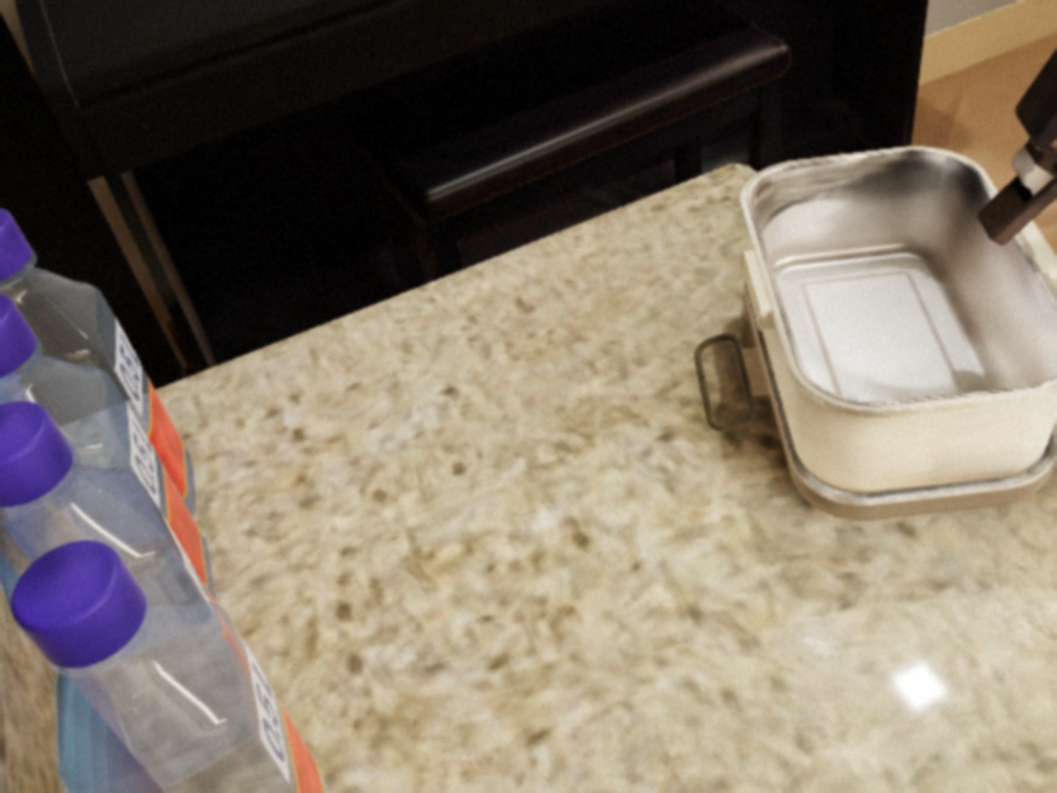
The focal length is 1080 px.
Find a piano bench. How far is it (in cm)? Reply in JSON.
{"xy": [502, 166], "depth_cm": 143.3}
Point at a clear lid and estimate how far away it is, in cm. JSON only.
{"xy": [874, 506], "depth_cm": 47.7}
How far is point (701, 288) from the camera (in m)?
0.622
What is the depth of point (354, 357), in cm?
62.4
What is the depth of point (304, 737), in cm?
45.3
